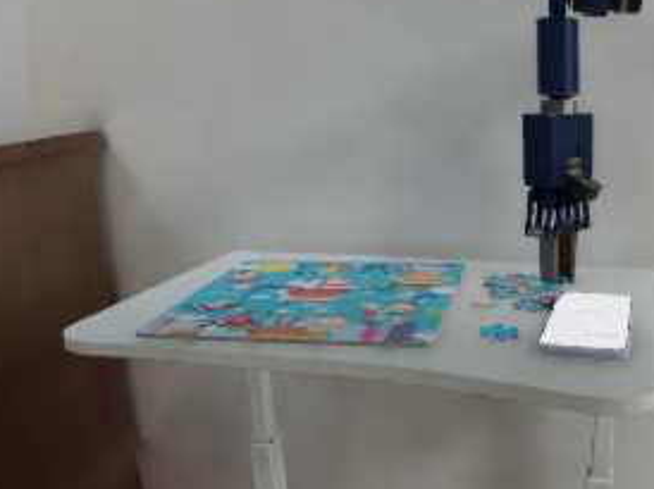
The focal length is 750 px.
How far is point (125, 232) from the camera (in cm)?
114.7
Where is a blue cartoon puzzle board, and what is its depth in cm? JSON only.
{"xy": [230, 311], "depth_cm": 77.4}
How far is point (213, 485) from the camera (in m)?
1.243
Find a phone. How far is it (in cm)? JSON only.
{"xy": [574, 332], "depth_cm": 65.8}
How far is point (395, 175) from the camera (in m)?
0.976
